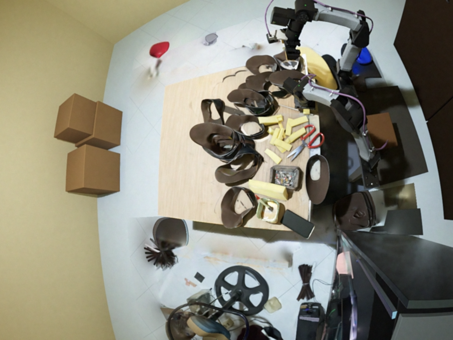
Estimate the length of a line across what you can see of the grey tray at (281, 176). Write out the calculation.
Actual span ≈ 16.1 cm
Opposite edges: (269, 175), (302, 179)
Span in pixels = sqrt((302 - 269)^2 + (179 - 175)^2) = 33 px
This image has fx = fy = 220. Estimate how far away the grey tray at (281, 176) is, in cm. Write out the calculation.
Distance from the camera = focal length * actual span / span in pixels = 220 * 16.1 / 33 = 107.3 cm
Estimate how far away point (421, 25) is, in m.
0.83
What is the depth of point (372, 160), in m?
0.75
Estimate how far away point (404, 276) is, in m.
0.34
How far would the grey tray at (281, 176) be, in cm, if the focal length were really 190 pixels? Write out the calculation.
Distance from the camera = focal length * actual span / span in pixels = 190 * 16.1 / 33 = 92.7 cm
